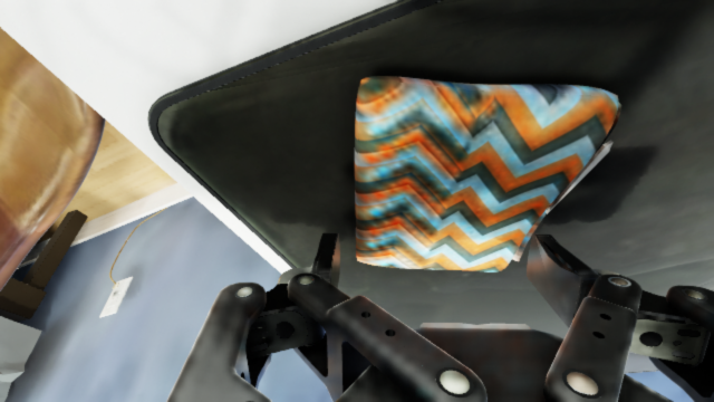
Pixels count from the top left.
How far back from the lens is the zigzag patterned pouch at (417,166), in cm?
about 12.0 centimeters

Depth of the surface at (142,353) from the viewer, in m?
about 0.851 meters

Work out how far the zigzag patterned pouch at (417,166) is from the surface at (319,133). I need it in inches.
about 1.5 inches

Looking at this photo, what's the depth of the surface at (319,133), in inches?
about 5.0 inches

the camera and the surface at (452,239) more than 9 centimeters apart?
yes

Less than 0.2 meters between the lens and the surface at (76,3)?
yes

